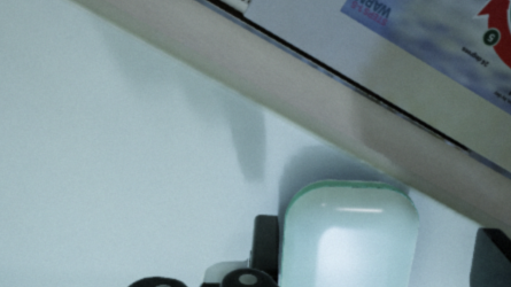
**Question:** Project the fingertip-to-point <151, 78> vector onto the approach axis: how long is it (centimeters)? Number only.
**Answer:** 1.1

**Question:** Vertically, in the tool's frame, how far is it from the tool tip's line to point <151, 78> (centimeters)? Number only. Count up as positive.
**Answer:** 5.1

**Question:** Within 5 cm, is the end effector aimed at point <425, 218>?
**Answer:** yes

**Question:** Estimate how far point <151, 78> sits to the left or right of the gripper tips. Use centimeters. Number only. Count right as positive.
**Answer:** -7.2

